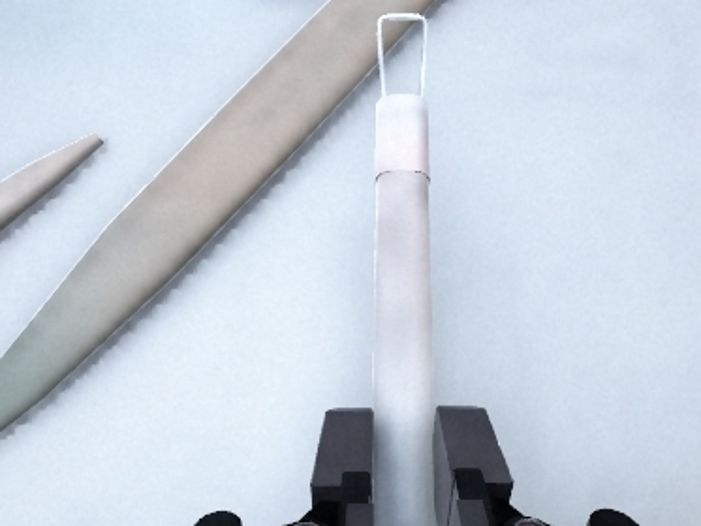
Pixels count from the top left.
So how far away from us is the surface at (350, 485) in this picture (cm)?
5.5
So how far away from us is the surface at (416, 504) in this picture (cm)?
6.9
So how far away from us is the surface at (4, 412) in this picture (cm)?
11.9
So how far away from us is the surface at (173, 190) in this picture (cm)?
14.2
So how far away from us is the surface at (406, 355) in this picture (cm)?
8.1
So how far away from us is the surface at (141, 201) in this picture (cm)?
14.1
